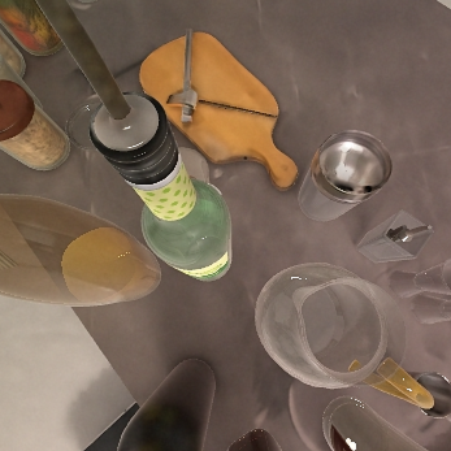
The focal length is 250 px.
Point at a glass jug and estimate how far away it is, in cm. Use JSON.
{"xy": [345, 342], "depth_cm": 33.5}
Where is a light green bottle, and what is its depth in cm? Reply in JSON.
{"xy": [198, 212], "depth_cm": 17.0}
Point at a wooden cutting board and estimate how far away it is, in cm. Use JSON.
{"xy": [252, 130], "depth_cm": 43.4}
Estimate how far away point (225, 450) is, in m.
0.330
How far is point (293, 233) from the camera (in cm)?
40.1
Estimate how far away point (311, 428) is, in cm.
33.4
